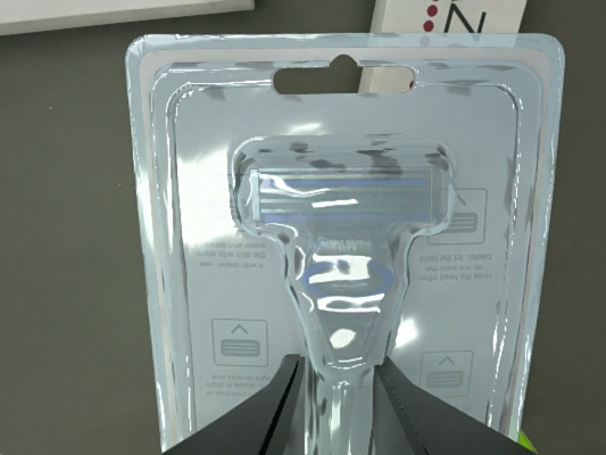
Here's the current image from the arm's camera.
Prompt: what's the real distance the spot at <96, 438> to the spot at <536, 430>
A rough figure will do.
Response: 27 cm

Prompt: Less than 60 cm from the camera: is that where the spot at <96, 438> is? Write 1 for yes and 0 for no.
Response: 1

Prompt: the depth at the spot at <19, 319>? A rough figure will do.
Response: 27 cm

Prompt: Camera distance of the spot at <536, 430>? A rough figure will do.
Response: 31 cm

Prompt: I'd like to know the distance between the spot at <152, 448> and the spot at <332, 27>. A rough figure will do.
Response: 26 cm

